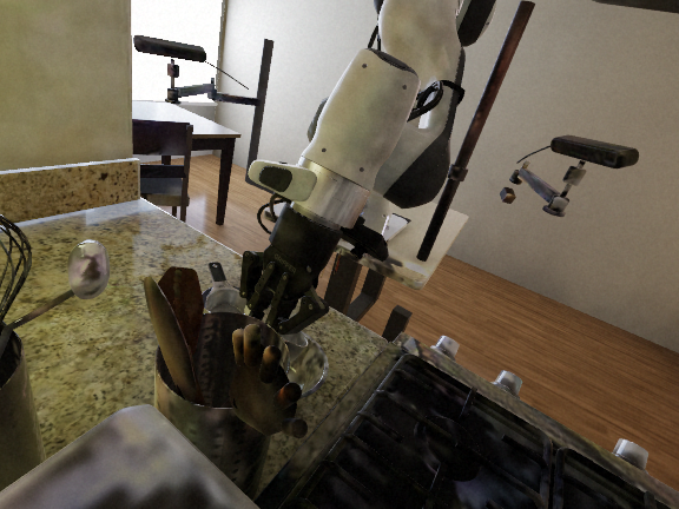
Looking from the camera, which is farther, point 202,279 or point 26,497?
point 202,279

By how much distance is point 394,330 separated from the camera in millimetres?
1714

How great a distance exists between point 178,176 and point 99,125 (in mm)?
1242

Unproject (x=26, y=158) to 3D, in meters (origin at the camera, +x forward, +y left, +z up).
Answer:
(0.687, 0.617, 0.189)

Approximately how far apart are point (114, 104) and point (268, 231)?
1.716ft

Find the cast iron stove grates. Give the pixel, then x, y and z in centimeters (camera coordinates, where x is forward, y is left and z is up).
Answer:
[311, 482], at (39.7, 3.1, -24.8)

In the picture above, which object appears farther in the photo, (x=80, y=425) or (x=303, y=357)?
(x=303, y=357)

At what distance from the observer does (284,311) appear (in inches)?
16.73

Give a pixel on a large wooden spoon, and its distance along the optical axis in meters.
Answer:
(170, 351), 0.253 meters

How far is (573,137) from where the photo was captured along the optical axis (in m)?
0.749

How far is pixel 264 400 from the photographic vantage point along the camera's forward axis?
0.720ft

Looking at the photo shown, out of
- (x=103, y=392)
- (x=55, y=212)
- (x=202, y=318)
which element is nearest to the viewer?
(x=202, y=318)

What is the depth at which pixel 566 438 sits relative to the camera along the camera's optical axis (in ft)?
1.847

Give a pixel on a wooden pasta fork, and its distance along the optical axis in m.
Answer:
[277,398], 0.198 m

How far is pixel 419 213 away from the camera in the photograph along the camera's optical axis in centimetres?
144.1

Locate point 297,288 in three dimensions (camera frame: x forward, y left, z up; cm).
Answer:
(40.6, 4.8, -3.8)

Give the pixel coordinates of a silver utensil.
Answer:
(86,286)

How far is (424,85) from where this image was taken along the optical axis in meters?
0.542

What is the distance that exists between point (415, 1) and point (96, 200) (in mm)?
776

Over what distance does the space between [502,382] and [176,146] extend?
1829 millimetres

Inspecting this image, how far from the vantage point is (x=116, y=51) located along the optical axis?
2.449 ft
